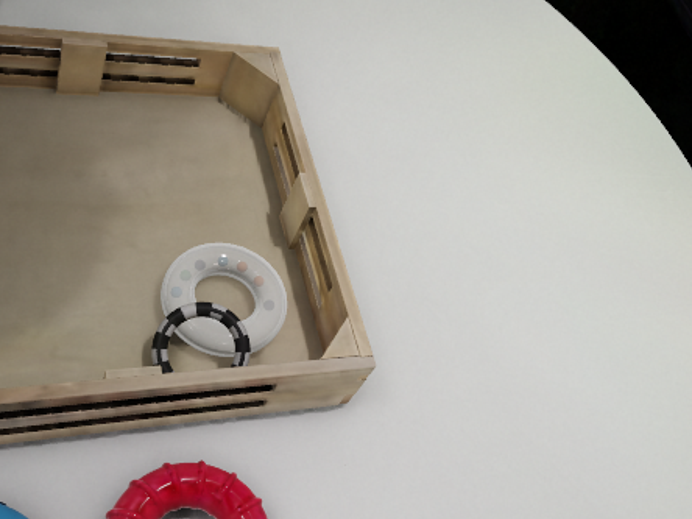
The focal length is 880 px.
quick check: the white ring @ (197, 267) or the point at (504, 247) closer to cam?
The white ring @ (197, 267)

Is it the point at (466, 223) or the wooden tray @ (89, 162) that's closer to the camera?
The wooden tray @ (89, 162)

Need the farther of the point at (490, 345) and the point at (655, 285) from the camera.
The point at (655, 285)

What distance is the point at (200, 95) from the camera at? Report lengths in m.
~0.701 meters

Compute the depth of the point at (114, 164) in camera coordinates. Report lengths in m.
~0.634 meters

